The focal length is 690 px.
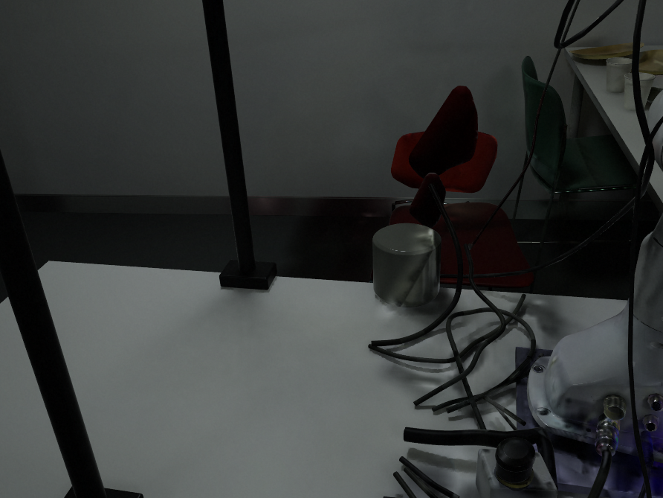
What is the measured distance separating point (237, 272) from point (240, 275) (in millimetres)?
15

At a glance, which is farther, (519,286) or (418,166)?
(519,286)

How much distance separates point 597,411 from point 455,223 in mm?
1284

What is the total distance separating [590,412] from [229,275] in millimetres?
636

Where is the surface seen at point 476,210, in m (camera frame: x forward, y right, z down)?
(2.133, 0.449, -0.119)

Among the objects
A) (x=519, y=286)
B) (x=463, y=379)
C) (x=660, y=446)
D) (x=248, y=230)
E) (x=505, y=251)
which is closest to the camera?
(x=660, y=446)

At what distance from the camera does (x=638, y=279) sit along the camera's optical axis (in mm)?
767

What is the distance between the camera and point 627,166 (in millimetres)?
2344

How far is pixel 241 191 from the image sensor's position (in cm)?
113.1

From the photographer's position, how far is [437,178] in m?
1.184

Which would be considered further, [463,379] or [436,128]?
[436,128]

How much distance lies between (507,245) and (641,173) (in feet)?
4.087

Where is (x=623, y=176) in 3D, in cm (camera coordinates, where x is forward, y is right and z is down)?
(227.5, 95.6, -23.9)

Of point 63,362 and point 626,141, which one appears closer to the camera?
point 63,362

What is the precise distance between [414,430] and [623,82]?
5.453 ft

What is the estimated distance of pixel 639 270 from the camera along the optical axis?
2.502 feet

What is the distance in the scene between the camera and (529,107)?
7.486 feet

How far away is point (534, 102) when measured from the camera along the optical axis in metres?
2.232

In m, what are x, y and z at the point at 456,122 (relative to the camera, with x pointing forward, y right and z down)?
(1.248, 0.226, -0.228)

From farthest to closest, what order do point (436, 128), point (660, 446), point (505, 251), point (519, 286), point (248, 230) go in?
point (505, 251), point (519, 286), point (436, 128), point (248, 230), point (660, 446)

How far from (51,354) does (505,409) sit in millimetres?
530

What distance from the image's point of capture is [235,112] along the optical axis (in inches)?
42.33

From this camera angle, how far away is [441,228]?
6.695 ft
